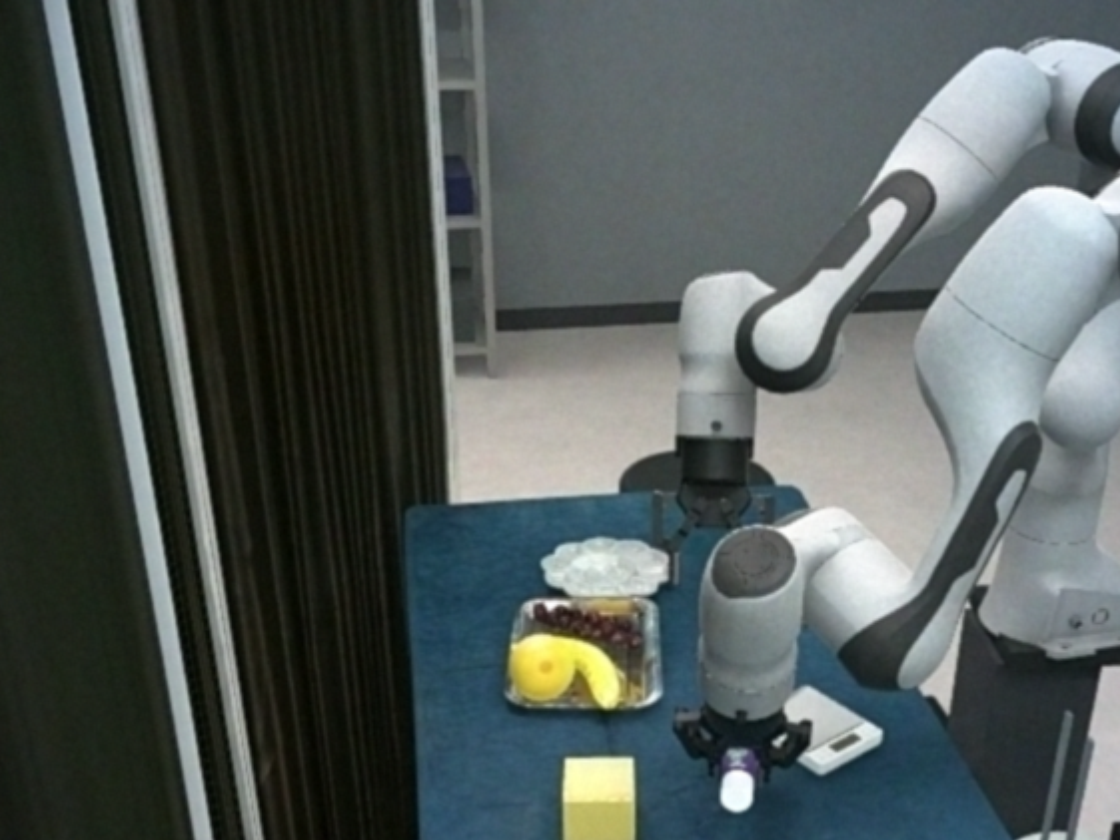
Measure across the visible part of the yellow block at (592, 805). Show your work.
Real size ≈ 7.1 cm
Edges: (562, 805), (634, 805)
Apparent size = 634 - 562 = 72 px
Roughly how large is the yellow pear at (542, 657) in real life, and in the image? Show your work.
Real size ≈ 7.7 cm
Edges: (542, 634), (542, 700)
Apparent size = 700 - 634 = 66 px
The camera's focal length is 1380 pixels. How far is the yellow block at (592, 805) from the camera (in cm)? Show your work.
Distance = focal length · real size / apparent size = 1380 · 7.1 / 72 = 136.1 cm
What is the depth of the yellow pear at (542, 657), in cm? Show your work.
Distance = focal length · real size / apparent size = 1380 · 7.7 / 66 = 161.0 cm
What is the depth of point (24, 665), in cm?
48.4
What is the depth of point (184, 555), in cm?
109.4
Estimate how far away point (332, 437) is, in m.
1.955
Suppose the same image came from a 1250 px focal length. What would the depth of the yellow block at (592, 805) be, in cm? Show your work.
Distance = focal length · real size / apparent size = 1250 · 7.1 / 72 = 123.3 cm
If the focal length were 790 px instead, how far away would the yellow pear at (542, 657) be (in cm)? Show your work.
Distance = focal length · real size / apparent size = 790 · 7.7 / 66 = 92.2 cm
